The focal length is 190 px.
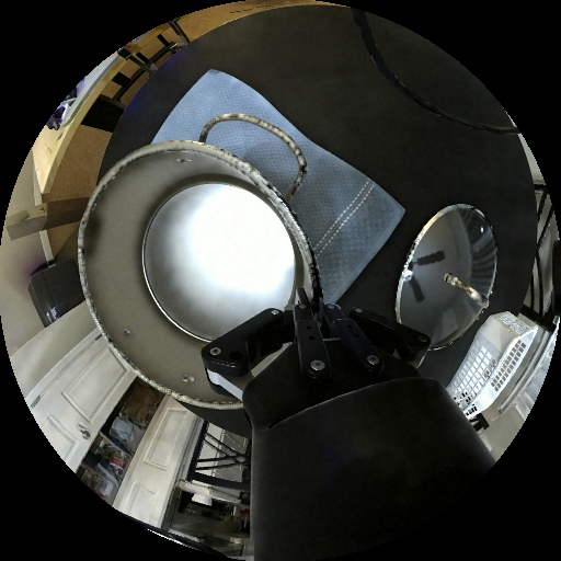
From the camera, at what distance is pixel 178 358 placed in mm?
226

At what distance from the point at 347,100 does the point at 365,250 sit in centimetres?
19.7

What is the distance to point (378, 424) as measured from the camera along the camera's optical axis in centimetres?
2.8

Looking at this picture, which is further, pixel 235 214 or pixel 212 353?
pixel 235 214

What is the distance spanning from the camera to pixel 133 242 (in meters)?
0.208

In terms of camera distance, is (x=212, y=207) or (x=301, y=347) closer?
(x=301, y=347)

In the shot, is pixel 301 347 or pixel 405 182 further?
pixel 405 182

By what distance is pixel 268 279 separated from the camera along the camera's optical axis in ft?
0.748

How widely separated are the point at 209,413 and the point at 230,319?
32.2 cm

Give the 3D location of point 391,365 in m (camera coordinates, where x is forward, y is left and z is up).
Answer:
(0.076, -0.053, -0.040)

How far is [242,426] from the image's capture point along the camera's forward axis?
39.0 centimetres

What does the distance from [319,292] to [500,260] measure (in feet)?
1.373

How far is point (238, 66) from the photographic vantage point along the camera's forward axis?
0.463 feet

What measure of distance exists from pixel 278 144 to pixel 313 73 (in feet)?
0.406

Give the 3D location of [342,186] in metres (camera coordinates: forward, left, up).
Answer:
(0.195, -0.070, 0.106)

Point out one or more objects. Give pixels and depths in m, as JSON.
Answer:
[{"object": "silver pot", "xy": [182, 266], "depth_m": 0.231}, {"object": "glass lid", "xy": [459, 292], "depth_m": 0.198}, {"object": "white plastic basket", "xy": [492, 334], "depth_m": 0.216}, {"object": "black chair", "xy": [222, 483], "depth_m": 0.486}]

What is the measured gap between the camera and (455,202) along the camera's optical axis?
0.609 feet

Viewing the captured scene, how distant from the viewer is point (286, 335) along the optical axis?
0.394 ft
